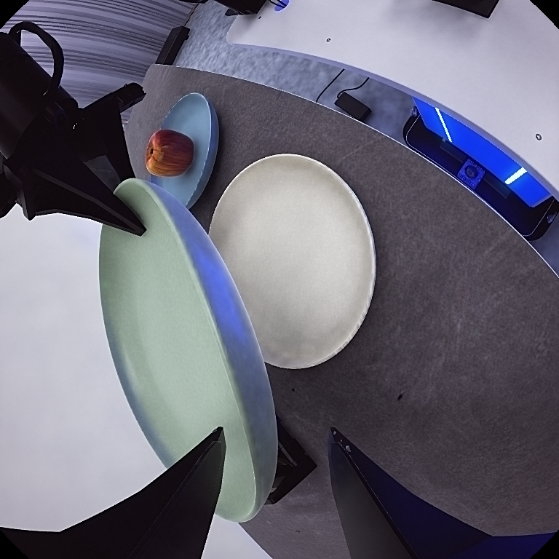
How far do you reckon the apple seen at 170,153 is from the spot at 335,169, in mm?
232 millimeters.
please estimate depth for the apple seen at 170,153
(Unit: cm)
30 centimeters.
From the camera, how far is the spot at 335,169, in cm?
21 centimeters.
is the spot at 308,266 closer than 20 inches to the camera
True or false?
True.
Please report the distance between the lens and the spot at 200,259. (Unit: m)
0.07 meters.
